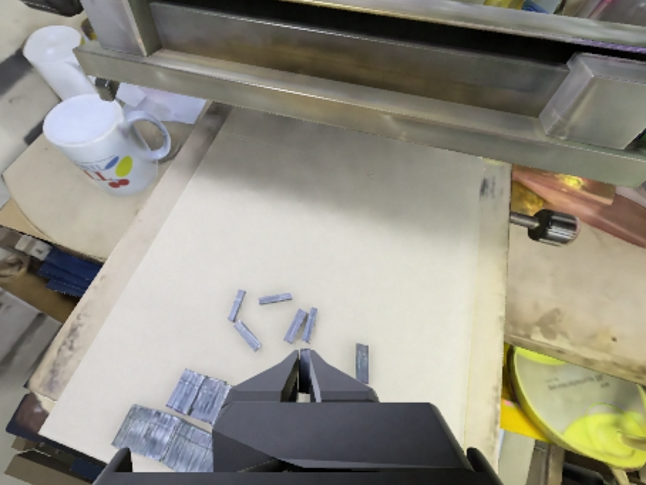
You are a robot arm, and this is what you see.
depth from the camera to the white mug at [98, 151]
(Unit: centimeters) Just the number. 30.7
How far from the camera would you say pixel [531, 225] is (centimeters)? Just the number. 28.5
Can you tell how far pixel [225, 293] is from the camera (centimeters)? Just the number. 21.3
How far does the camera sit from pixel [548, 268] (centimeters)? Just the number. 36.6
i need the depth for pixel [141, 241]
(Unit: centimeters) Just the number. 23.4
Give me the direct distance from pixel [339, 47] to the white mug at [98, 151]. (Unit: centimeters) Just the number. 32.2
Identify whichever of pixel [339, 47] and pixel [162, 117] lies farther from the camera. pixel [162, 117]
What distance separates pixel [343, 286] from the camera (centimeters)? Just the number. 21.9
